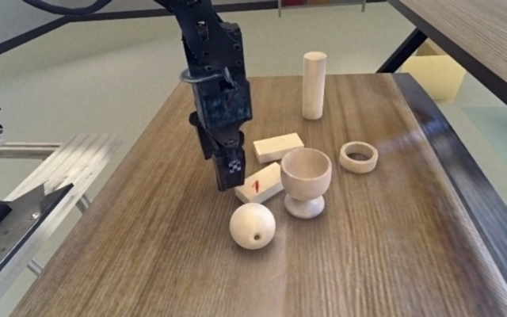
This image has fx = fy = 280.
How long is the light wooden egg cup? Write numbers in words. Seventy-one millimetres
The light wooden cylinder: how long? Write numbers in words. Ninety-six millimetres
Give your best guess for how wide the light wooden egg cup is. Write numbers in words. Forty-four millimetres
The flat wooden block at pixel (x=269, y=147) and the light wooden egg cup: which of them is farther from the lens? The flat wooden block
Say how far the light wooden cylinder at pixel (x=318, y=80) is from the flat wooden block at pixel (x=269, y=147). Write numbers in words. One hundred eighteen millimetres
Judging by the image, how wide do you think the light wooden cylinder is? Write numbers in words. Twenty-eight millimetres
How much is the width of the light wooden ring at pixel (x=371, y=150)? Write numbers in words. Forty-two millimetres
